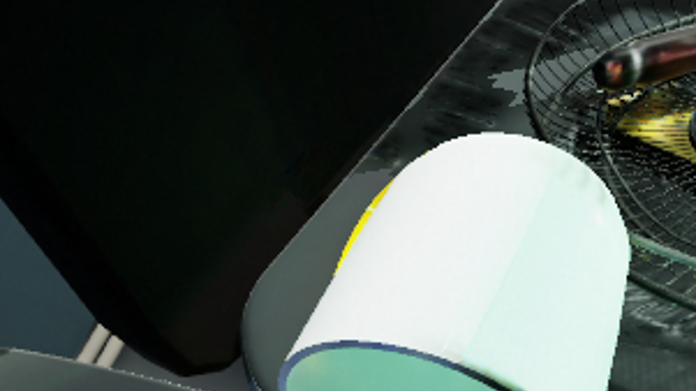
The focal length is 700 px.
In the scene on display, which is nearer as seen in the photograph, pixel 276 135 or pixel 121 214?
pixel 121 214

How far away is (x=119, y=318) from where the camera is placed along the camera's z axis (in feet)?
1.09

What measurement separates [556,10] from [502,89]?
10.7 cm

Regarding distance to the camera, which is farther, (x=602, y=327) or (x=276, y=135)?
(x=276, y=135)

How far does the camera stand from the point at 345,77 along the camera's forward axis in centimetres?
43.2

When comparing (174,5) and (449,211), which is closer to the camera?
(449,211)

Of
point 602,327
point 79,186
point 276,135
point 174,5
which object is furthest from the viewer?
point 276,135

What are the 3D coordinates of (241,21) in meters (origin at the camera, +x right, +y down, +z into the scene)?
(-0.052, -0.083, 0.354)

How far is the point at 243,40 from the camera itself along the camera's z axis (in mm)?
358

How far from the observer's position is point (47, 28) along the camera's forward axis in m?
0.27

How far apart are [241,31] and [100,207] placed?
4.50 inches

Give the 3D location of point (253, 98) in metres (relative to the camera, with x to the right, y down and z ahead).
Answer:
(-0.049, -0.049, 0.369)

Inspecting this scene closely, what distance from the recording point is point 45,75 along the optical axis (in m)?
0.27

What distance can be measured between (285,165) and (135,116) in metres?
0.11

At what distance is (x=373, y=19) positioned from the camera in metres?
0.45

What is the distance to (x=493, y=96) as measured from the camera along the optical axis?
47.8 cm

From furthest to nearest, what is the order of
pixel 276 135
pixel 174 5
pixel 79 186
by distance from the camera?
1. pixel 276 135
2. pixel 174 5
3. pixel 79 186

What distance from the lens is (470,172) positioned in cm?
26.0

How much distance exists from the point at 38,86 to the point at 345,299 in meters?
0.14

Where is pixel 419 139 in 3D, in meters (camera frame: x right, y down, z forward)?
(0.046, -0.034, 0.453)

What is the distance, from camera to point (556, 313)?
0.22 m

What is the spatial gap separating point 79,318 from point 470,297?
3.530 ft
